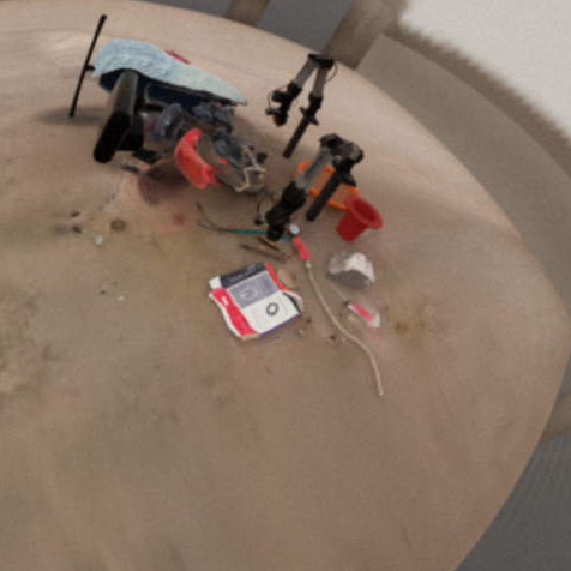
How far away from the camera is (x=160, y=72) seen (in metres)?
1.121

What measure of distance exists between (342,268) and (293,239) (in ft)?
0.853

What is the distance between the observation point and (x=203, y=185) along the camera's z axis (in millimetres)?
1142

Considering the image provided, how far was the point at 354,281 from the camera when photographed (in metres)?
1.354

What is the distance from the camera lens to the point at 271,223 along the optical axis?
3.528ft

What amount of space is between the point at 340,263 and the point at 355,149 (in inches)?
20.55

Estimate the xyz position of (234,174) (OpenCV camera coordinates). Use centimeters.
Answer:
(-20.6, -44.8, 115.2)

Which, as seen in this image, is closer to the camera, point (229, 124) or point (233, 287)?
point (233, 287)

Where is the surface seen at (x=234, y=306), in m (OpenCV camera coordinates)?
(-0.178, 0.073, 1.040)

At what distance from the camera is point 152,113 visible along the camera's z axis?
106.2 centimetres

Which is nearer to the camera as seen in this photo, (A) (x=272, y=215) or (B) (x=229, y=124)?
(A) (x=272, y=215)

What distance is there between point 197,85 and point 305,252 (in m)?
1.046

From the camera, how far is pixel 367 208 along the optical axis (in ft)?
5.218

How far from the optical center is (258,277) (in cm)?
113.7

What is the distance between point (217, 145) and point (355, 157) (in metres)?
0.599

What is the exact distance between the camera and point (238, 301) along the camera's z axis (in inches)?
41.43

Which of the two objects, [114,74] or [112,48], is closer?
[112,48]
